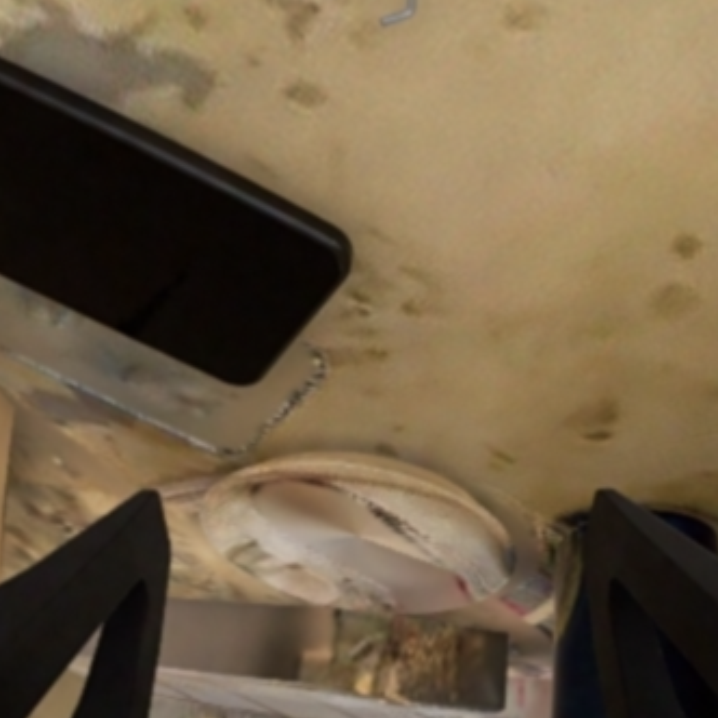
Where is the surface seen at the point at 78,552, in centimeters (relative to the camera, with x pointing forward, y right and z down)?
(8.5, -3.5, 2.4)

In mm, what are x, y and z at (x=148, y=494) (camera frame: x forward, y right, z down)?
(108, -32, 20)

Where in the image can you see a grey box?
[299, 647]

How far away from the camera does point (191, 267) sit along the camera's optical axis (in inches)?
8.30

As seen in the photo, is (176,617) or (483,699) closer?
(483,699)

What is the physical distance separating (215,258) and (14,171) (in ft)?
0.21

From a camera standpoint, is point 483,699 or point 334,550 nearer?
point 334,550

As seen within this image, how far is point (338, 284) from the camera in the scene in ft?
0.69

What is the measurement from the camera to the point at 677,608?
79mm

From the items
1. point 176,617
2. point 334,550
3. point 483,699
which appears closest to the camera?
point 334,550

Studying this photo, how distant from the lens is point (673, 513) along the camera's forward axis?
281mm

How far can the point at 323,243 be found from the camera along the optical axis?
0.20 metres

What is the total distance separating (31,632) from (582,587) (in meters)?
0.25

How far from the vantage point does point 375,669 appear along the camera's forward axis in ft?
1.25

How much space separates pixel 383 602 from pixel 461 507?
0.340 ft

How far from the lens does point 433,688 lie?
37.5 cm

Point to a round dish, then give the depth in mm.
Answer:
[325,539], 334 mm

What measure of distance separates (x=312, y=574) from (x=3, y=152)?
258mm

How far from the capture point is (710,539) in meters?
0.28
